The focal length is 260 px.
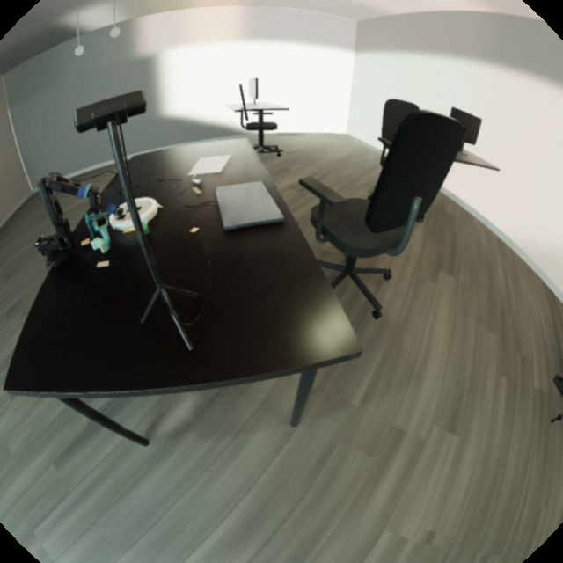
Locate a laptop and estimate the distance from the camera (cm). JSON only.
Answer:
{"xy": [249, 197], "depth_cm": 81.0}

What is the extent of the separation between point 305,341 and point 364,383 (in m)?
0.86

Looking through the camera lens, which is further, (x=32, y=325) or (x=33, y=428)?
(x=33, y=428)

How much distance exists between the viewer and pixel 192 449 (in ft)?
2.87

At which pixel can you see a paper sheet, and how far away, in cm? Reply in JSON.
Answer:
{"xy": [210, 162], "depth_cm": 113.8}

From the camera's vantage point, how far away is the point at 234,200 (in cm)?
79.5

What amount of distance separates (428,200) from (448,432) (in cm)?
112.5

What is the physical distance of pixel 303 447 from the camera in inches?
35.81

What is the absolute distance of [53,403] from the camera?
2.905 ft

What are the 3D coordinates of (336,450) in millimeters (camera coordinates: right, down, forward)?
(231, 713, 894)

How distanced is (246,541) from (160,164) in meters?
1.79

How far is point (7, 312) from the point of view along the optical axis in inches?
49.43

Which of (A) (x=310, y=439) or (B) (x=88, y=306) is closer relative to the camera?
(B) (x=88, y=306)

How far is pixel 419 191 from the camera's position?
36.42 inches

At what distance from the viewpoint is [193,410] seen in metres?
1.00

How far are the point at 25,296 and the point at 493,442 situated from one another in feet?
11.26

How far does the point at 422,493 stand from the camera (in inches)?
27.75

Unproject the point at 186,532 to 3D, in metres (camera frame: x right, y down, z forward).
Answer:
(-0.370, 0.982, 0.600)

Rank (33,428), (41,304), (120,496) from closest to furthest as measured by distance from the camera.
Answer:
(41,304), (120,496), (33,428)
